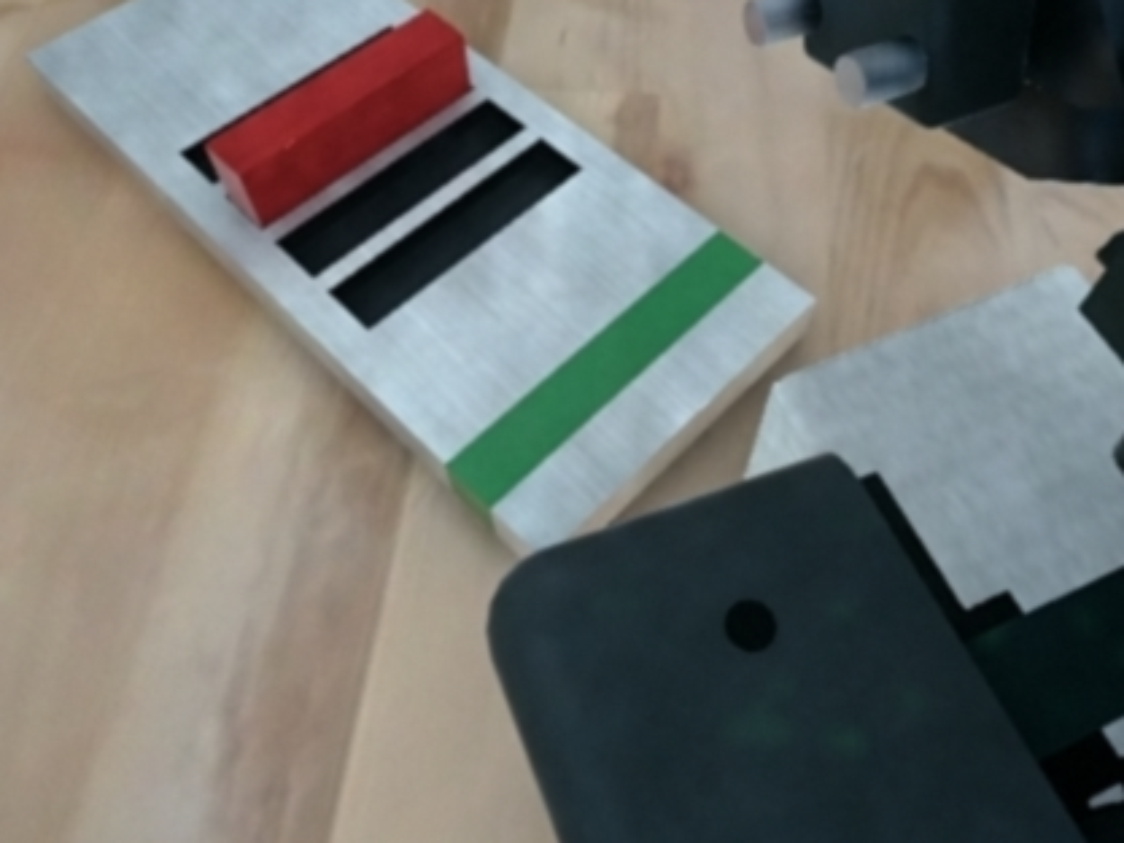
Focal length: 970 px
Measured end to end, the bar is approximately 0.068 metres.
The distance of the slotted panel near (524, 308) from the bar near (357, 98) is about 0.064 metres.
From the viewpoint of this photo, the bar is 0.227 metres away.
